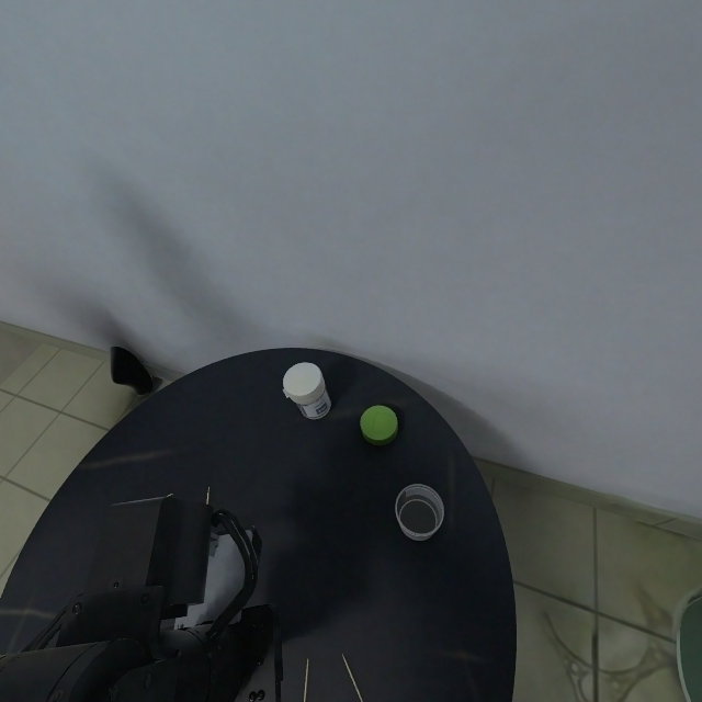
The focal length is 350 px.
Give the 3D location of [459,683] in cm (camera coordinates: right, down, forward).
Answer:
(10.2, 31.3, 33.1)

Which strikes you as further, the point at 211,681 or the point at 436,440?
the point at 436,440

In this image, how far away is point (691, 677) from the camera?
561 millimetres

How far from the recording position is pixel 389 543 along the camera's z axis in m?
0.40

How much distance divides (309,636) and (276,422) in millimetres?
249

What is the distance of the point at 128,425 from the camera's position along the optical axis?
0.54 metres

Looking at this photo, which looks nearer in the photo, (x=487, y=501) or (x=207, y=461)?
(x=487, y=501)

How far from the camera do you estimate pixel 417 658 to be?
0.34 m

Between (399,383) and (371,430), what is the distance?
9.4cm

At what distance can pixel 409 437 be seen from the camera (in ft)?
1.55

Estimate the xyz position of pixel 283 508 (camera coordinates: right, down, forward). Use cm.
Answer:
(-8.5, 19.8, 44.2)

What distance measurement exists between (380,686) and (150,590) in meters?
0.28

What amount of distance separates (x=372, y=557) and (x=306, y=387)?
0.21 m

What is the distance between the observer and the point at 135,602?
187 mm

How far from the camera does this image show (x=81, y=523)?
0.46 metres

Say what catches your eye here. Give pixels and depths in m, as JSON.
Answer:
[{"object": "clear round container", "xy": [410, 512], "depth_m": 0.419}, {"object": "green round lid", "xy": [376, 433], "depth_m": 0.457}]

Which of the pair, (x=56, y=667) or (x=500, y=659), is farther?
(x=500, y=659)

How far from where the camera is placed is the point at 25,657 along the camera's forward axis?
0.14 meters
